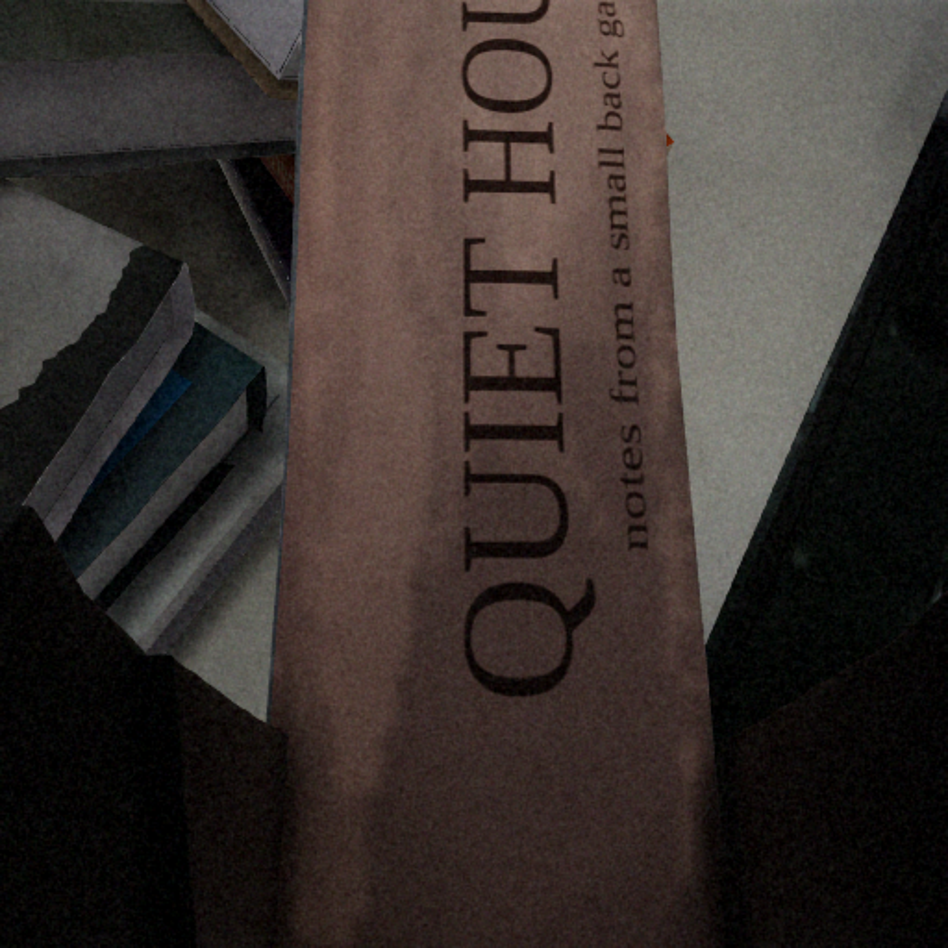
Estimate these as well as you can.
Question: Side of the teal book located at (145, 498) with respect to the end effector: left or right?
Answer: Left.

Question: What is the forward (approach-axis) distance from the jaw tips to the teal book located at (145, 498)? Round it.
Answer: 0.15 meters.

